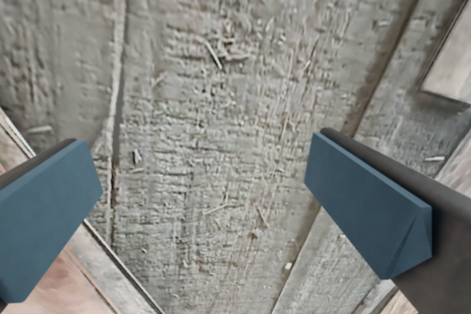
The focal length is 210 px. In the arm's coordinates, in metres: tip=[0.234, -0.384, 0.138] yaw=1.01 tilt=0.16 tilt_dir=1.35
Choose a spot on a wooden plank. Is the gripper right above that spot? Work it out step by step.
Wooden plank: at (9, 122)
Going straight down, the gripper lands at: (184, 116)
Error right in the picture: about -0.102 m
Error up in the picture: about 0.007 m, after correcting for the viewing angle (in raw pixels, the point is below the landing spot)
Picture right, in the arm's axes = (cos(yaw), sin(yaw)) = (cos(1.01), sin(1.01)) = (0.532, 0.847)
Picture up, in the arm's axes = (-sin(yaw), cos(yaw)) = (-0.847, 0.532)
Move = error right * picture right + error up * picture up = -0.102 * (0.532, 0.847) + 0.007 * (-0.847, 0.532) = (-0.060, -0.083) m
New position = tip + move = (0.234, -0.384) + (-0.060, -0.083) = (0.174, -0.467) m
Distance to move = sqrt((-0.060)^2 + (-0.083)^2) = 0.102 m
Lined up (within 0.02 m)? 0.102 >= 0.02, so no
